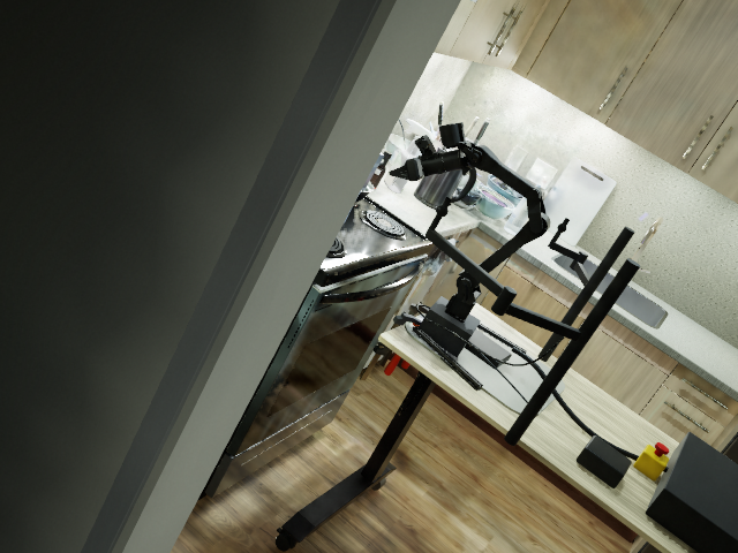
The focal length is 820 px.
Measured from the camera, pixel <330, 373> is 2.7 m away.
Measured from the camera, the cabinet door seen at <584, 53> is 3.6 m away.
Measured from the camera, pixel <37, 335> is 1.2 m away.
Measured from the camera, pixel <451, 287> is 3.7 m away.
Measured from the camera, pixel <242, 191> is 1.0 m away.
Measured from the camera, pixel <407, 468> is 3.3 m away.
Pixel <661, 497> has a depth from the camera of 2.0 m.
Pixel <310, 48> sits 0.9 m from the camera.
